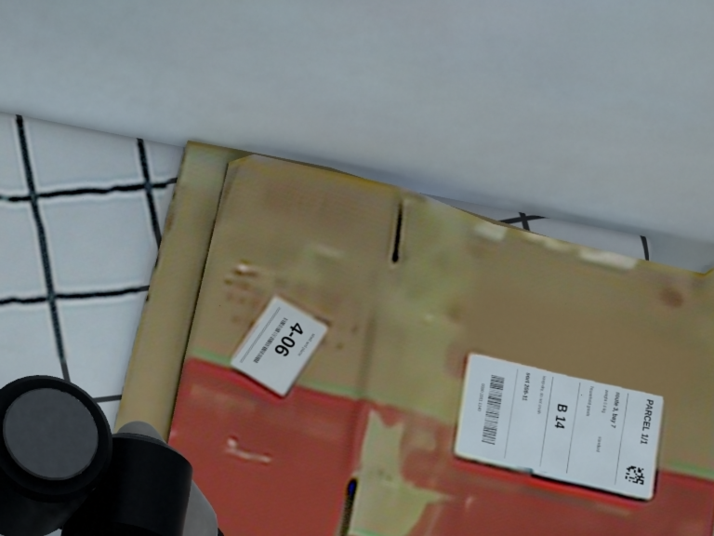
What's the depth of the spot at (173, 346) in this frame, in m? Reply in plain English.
2.16 m.
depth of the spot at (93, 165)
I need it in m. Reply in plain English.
Depth: 2.21 m.
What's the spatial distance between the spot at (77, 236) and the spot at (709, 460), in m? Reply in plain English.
The distance is about 0.43 m.
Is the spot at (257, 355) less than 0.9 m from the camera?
Nope
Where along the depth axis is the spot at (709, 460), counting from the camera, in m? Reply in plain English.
Close to 2.16 m.
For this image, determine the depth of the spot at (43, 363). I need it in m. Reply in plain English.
It's 2.15 m away.
